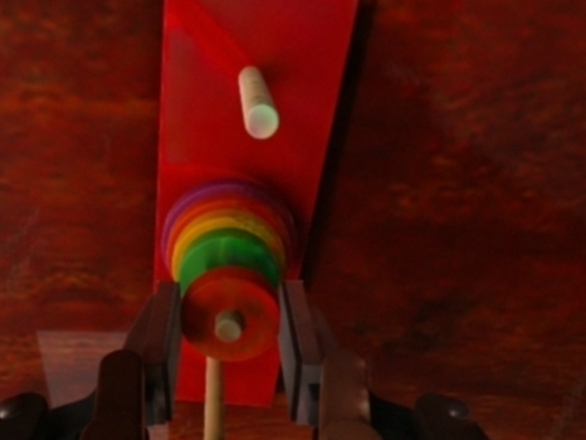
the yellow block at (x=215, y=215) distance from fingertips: 3 cm
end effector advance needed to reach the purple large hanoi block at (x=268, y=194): 4 cm
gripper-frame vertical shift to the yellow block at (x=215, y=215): 2 cm up
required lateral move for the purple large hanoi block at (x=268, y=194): right
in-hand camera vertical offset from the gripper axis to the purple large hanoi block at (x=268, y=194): 2 cm up
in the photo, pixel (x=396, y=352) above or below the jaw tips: below
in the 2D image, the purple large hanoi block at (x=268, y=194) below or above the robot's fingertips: above
